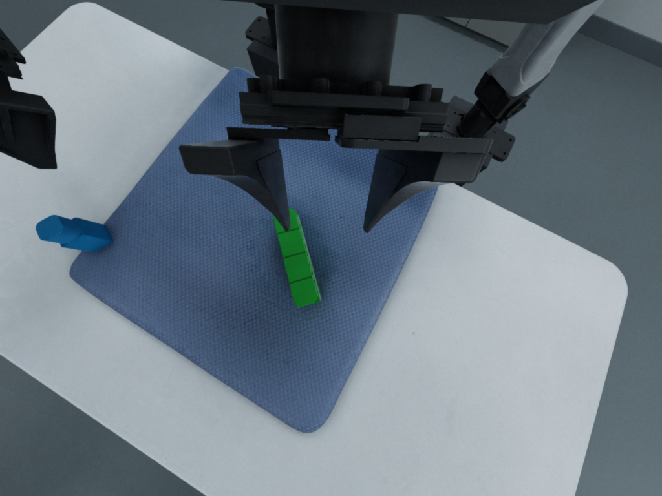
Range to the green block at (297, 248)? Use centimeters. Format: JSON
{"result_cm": 25.7}
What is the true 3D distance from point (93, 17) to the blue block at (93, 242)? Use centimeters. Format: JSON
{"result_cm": 51.1}
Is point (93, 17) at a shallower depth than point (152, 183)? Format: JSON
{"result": false}
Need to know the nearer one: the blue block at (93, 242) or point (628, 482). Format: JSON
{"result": "blue block at (93, 242)"}
